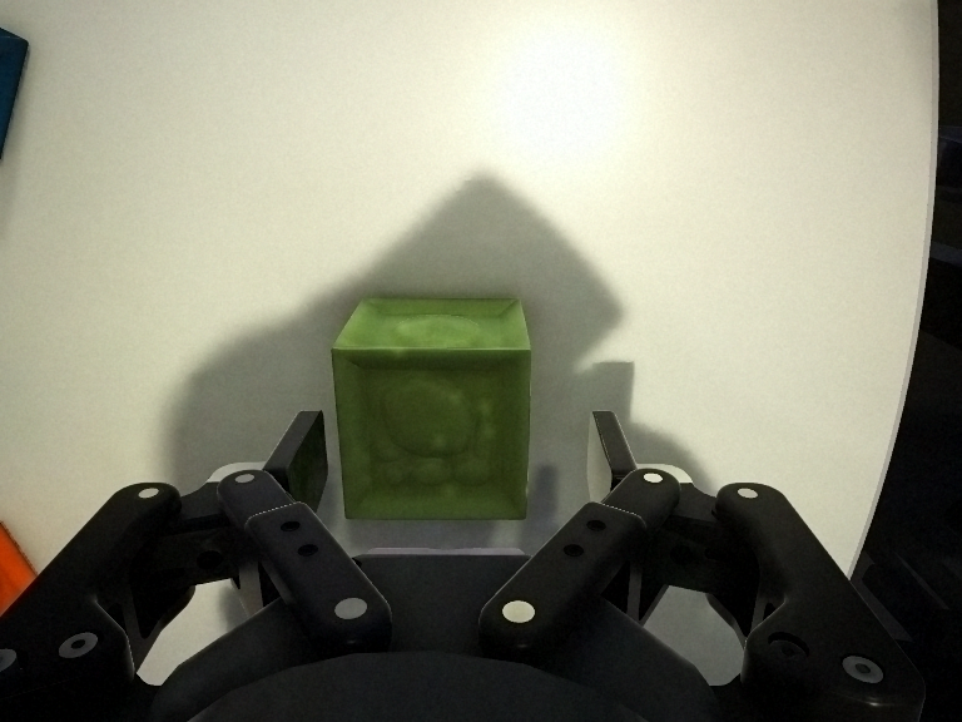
the spot at 175,159 left or right of hand ... left
the spot at 416,14 left-right relation to gripper ... left
the spot at 789,161 horizontal side vs hand ... right
the spot at 175,159 depth estimate (mm) ... 219
fingers to the spot at 789,161 forward along the gripper's axis (mm) ... 42
the spot at 416,14 along-axis offset from the gripper tips (mm) ... 42
